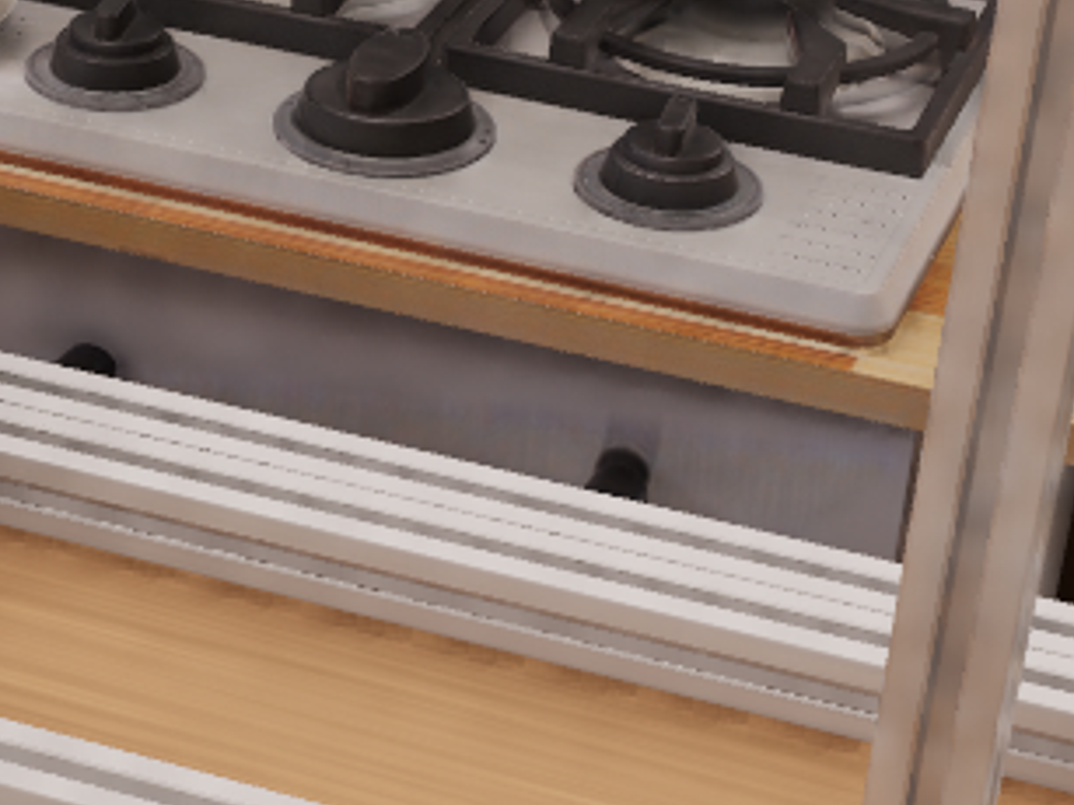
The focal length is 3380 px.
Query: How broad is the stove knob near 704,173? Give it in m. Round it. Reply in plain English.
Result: Edge to edge, the stove knob near 704,173 spans 0.03m.
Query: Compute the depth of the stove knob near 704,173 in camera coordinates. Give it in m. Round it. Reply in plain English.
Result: The picture puts the stove knob near 704,173 at a depth of 0.86m.
